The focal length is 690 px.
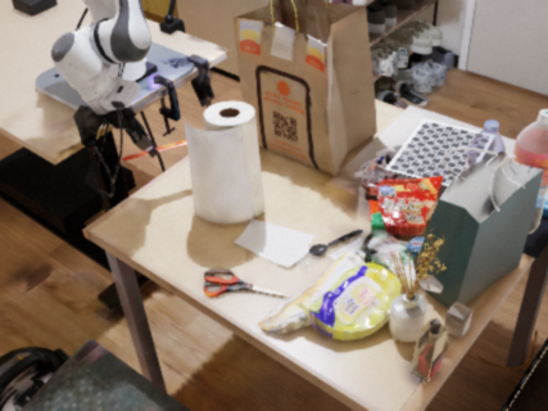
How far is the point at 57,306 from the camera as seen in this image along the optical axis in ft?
8.34

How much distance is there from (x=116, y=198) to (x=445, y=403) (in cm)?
123.1

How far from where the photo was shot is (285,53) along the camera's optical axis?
5.499 feet

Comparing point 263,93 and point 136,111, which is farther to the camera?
point 136,111

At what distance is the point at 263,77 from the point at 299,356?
0.73 metres

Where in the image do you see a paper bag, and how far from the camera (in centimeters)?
[299,49], 164.0 centimeters

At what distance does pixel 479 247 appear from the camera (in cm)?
133.3

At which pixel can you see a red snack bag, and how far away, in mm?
(397, 197), 1648 mm

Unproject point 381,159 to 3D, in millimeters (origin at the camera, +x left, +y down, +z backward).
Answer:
(-272, -115, -1755)

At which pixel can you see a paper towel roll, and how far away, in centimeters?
(229, 134), 152.1 centimeters

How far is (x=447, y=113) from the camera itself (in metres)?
3.33

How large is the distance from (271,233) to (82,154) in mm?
1529

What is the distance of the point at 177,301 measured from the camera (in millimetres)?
2528

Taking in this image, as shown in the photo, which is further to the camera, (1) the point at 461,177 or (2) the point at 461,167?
(2) the point at 461,167

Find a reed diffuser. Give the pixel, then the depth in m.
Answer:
[401, 324], 1.365 m

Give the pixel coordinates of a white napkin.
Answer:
(272, 244)

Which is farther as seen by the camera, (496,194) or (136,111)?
(136,111)

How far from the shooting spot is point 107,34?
59.16 inches

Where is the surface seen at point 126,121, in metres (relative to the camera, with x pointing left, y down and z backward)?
(0.342, -0.195, -1.607)

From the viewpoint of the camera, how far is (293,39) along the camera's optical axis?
163.9cm

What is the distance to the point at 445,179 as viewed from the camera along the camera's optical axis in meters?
1.71

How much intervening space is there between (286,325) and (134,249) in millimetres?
450
